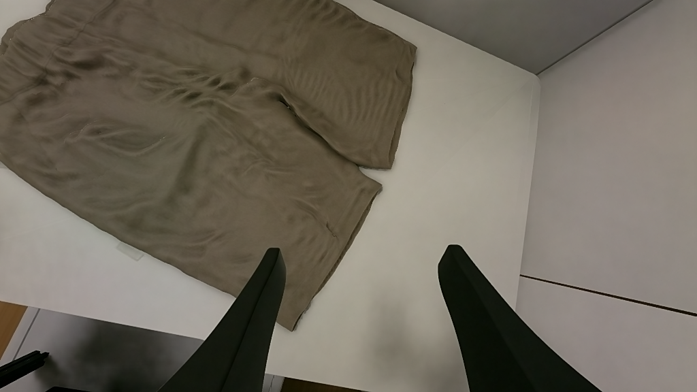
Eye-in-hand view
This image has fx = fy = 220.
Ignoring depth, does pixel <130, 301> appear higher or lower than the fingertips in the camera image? In the camera image, pixel <130, 301> appears lower than the fingertips.
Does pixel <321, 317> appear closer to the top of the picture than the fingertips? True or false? False.
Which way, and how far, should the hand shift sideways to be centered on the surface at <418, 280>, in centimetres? Roughly 10.1 centimetres to the right for the surface at <418, 280>.
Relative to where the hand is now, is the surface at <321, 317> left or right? Easy: left.
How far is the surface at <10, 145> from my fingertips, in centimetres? 42.8 centimetres from the fingertips.
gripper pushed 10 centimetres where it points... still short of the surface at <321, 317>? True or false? false
